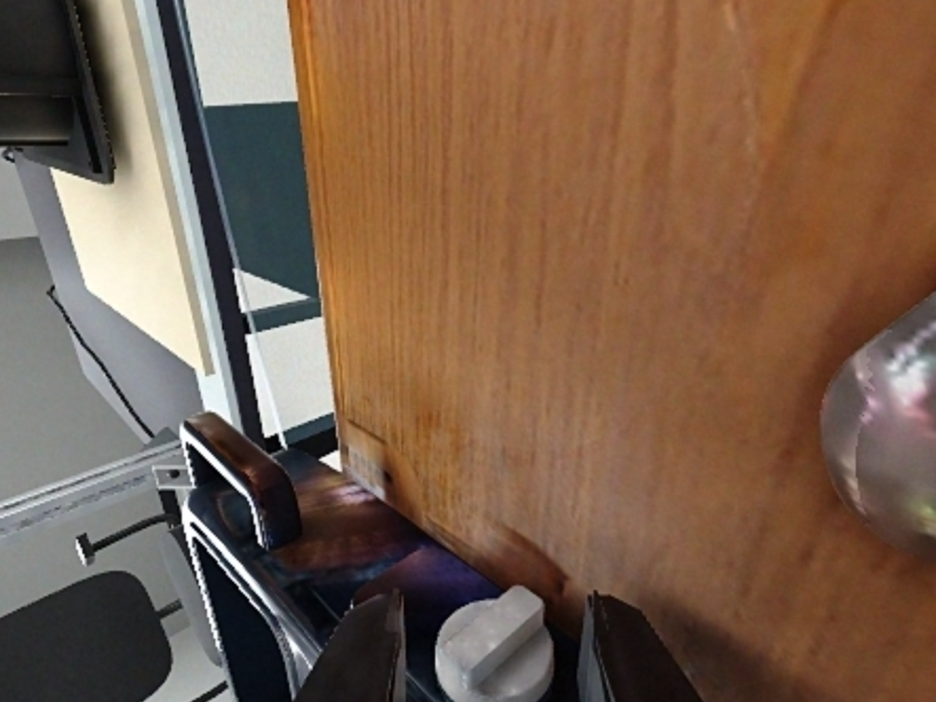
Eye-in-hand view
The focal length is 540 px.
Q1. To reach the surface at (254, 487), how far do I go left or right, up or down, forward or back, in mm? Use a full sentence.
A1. Measured from the fingertips in the gripper frame, the surface at (254, 487) lies 67 mm left, 3 mm up and 54 mm forward.

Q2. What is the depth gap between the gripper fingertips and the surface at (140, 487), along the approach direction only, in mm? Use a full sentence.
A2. Along the tool axis, the surface at (140, 487) sits beyond the tool tip by 234 mm.

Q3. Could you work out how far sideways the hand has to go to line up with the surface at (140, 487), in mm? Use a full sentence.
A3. I need to move sideways to line up with the surface at (140, 487), and the move is 228 mm left.

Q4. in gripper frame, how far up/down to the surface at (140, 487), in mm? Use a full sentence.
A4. The up/down move of the end effector in its own frame that lines it up with the surface at (140, 487) is 104 mm down.

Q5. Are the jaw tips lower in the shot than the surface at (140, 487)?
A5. Yes.

